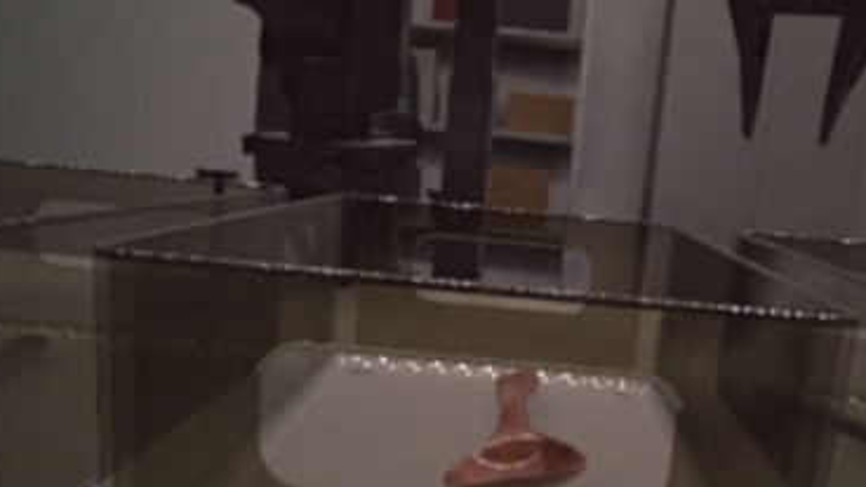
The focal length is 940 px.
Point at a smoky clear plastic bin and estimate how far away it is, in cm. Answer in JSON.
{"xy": [234, 344], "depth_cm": 18.0}
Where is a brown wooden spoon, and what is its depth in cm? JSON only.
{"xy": [507, 455], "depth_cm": 29.4}
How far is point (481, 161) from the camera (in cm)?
97.3
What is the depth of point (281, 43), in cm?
61.6
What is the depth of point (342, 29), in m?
0.59
